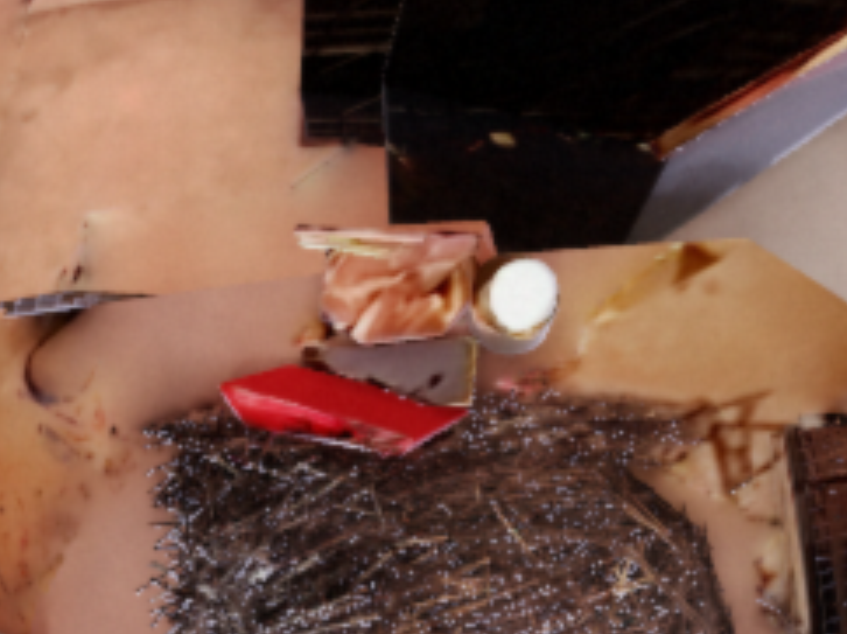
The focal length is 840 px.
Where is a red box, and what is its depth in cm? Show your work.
Location: (323, 418)
Edge pixels: (220, 386), (443, 430)
Span in the image = sqrt((443 - 220)**2 + (430 - 386)**2) = 227 px
Real span ~ 23.2 cm
Distance = focal length * real span / span in the image = 840 * 23.2 / 227 = 85.9 cm
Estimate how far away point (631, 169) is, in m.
1.157
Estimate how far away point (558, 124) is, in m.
1.096
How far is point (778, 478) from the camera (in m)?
0.895
